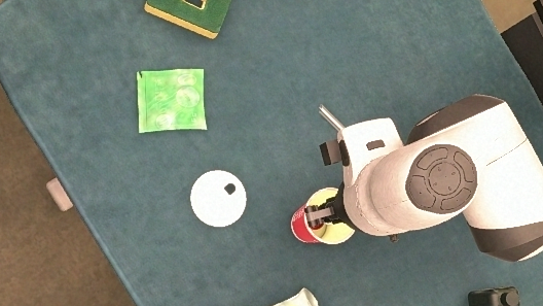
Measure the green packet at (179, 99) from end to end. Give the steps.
Physical span ≈ 9.4 cm
Edge pixels: (137, 101), (203, 98)
Span in pixels = √((203 − 137)² + (101 − 98)²) = 66 px
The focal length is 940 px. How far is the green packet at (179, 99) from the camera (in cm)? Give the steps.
Distance = focal length × physical span / span in pixels = 940 × 9.4 / 66 = 133.9 cm
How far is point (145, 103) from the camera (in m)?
1.330
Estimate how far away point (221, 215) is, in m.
1.330
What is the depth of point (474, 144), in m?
0.941
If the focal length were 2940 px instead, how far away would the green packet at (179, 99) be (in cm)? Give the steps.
Distance = focal length × physical span / span in pixels = 2940 × 9.4 / 66 = 418.7 cm
